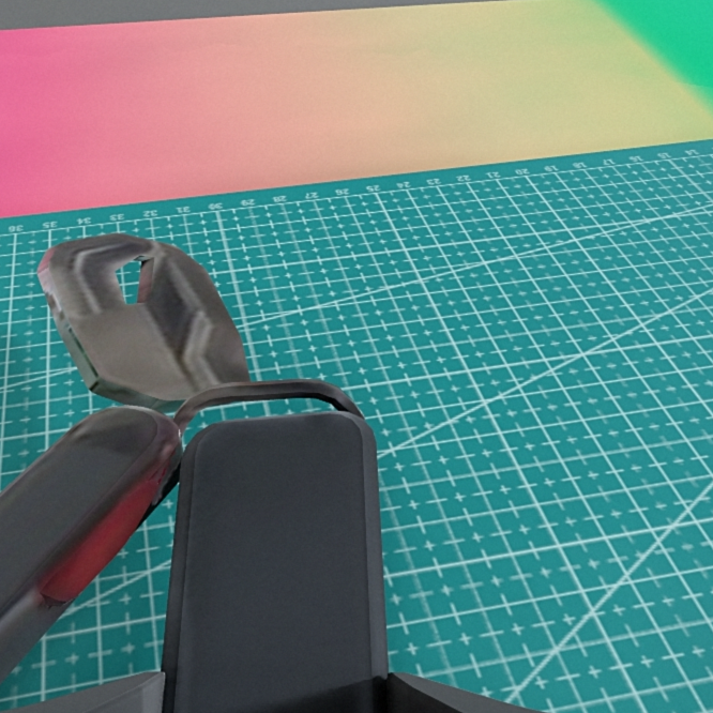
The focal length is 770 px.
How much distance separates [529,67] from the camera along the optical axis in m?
0.317

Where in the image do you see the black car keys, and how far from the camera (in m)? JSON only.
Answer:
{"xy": [298, 556], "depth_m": 0.103}

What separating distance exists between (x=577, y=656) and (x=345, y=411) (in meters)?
0.062

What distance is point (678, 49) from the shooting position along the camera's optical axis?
1.095 ft

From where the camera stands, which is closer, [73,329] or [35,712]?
[35,712]

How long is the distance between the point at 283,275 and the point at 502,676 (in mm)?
118

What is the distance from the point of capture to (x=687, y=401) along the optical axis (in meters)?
0.185

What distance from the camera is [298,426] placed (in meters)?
0.118

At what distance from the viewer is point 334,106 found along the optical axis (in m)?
0.288

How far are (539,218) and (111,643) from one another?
17.0 centimetres

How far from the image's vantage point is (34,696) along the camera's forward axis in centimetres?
12.5

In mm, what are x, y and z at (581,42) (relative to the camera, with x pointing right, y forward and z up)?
(93, 336, 130)

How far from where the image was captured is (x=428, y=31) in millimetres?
339

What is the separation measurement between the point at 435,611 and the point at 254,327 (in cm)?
8.6

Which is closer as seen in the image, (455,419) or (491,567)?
(491,567)

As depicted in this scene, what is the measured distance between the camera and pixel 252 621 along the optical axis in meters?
0.096

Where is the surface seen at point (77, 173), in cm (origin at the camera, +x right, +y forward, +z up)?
(-9.2, 24.9, 6.1)

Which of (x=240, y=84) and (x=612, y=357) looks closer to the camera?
(x=612, y=357)
